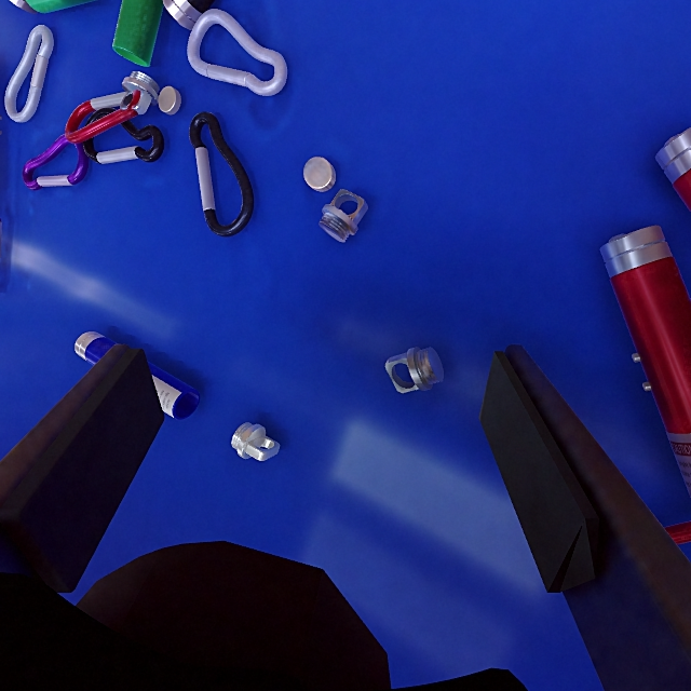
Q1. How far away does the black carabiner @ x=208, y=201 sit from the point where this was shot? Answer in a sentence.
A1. I'd estimate 15.2 cm.

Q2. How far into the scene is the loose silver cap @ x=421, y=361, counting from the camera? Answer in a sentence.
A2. It's 11.5 cm away.

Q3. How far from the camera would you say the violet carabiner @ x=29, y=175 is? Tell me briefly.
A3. 19.8 cm or so.

